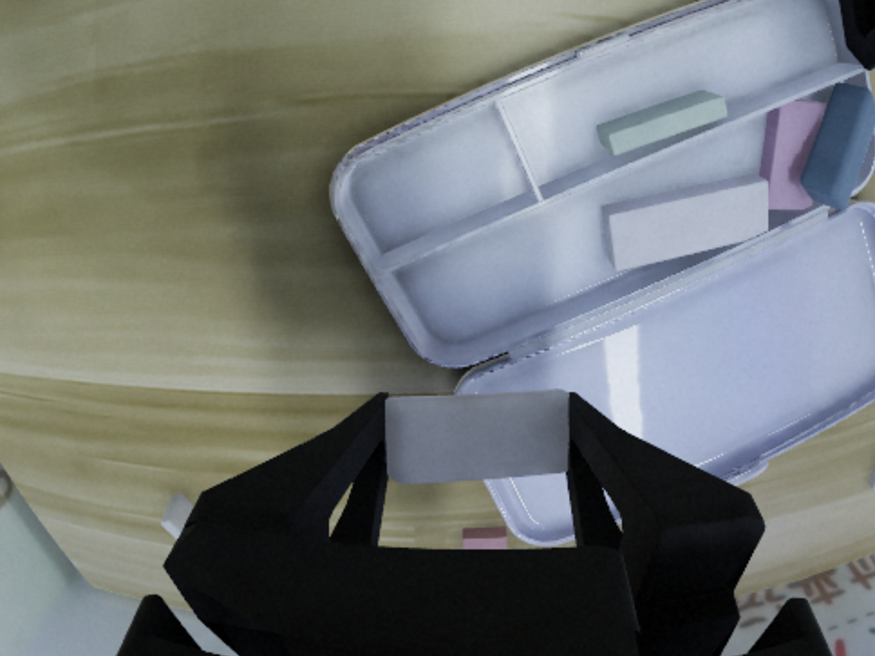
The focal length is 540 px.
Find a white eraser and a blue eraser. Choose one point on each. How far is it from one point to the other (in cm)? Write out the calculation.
White eraser: pixel (523, 418), depth ≈ 14.0 cm
Blue eraser: pixel (843, 129), depth ≈ 15.7 cm
Difference in the image plane ≈ 14.7 cm
Depth difference = 15.7 - 14.0 = 1.7 cm
Total distance = √(difference in the image plane² + depth difference²) = √(14.7² + 1.7²) = 14.8 cm
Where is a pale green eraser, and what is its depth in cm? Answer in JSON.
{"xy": [635, 136], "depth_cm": 16.1}
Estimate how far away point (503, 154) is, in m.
0.18
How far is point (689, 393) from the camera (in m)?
0.21
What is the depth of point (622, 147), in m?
0.16
